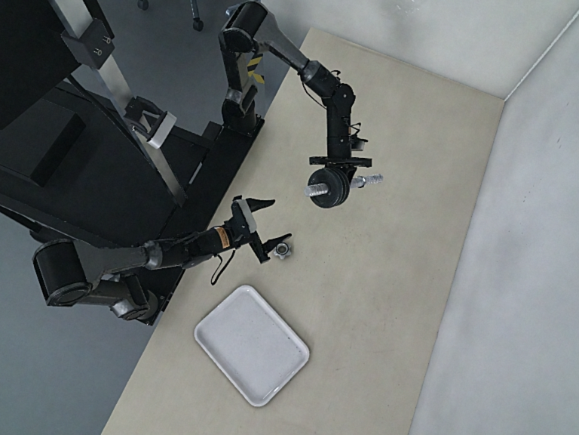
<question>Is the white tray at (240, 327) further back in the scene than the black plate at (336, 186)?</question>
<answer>yes</answer>
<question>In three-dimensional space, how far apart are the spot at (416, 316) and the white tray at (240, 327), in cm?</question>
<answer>47.6</answer>
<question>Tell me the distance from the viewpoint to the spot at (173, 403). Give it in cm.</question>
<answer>106.7</answer>
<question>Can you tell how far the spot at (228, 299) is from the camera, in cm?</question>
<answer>114.5</answer>
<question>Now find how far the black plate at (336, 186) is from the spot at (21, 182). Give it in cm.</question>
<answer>93.2</answer>
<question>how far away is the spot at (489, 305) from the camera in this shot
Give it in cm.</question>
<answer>88.9</answer>
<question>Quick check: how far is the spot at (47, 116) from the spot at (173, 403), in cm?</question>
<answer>87.8</answer>
